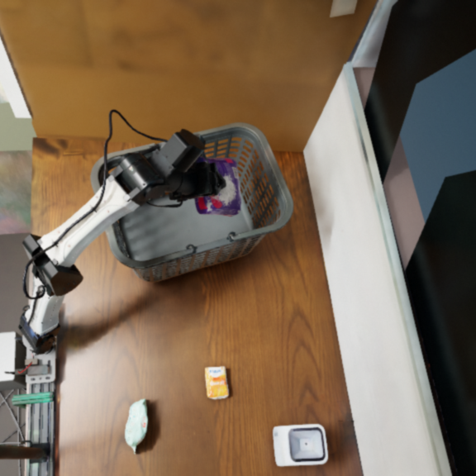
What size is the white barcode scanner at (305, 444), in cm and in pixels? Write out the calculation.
Actual span: about 12.8 cm
Opposite edges: (274, 446), (326, 443)
Span in the image = sqrt((326 - 274)^2 + (446 - 443)^2) = 52 px
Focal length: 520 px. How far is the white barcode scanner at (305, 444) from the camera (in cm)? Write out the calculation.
Distance from the camera = focal length * actual span / span in the image = 520 * 12.8 / 52 = 128.0 cm
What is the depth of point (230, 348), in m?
1.356
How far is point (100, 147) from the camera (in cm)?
155.0
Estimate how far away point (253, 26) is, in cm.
115.2
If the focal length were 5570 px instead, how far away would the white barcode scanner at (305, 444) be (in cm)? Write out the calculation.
Distance from the camera = focal length * actual span / span in the image = 5570 * 12.8 / 52 = 1371.1 cm
